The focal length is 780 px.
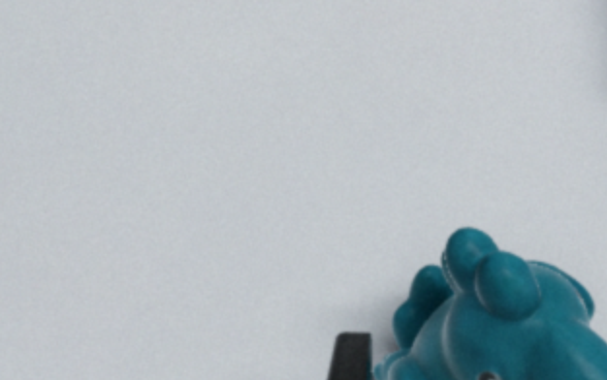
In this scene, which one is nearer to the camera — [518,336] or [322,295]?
[518,336]

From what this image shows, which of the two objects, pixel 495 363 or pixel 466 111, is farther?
pixel 466 111

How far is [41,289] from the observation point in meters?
0.236

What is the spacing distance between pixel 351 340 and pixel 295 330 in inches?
2.80

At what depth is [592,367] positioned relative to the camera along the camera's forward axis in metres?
0.138

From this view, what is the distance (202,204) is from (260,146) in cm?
2.7

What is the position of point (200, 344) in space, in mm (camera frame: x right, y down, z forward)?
(-28, 43, 221)

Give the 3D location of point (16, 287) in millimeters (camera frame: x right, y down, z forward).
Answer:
(-82, 29, 237)

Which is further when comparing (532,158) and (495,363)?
(532,158)

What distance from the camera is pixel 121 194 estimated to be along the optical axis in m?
0.250

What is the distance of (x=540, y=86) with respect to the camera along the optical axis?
0.254 meters

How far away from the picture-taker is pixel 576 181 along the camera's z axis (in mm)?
234

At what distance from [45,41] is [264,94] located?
3.17 inches

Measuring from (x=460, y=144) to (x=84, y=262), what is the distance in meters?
0.120

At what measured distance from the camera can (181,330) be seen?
224 millimetres

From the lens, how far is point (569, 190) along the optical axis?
0.233 meters

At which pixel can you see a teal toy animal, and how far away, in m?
(485, 355), 0.149 m

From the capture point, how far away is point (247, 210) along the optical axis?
0.242 meters
